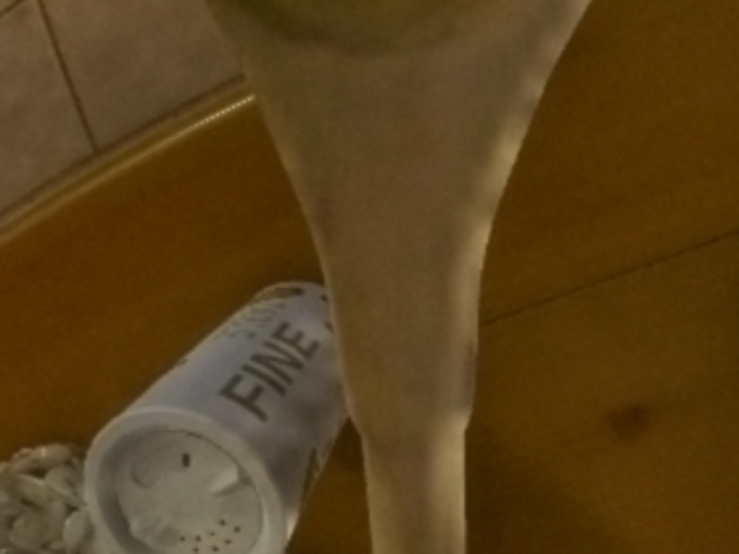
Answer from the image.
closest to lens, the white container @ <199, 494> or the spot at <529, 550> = white container @ <199, 494>
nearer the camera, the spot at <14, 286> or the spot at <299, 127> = spot at <299, 127>
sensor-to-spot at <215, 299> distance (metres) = 0.216
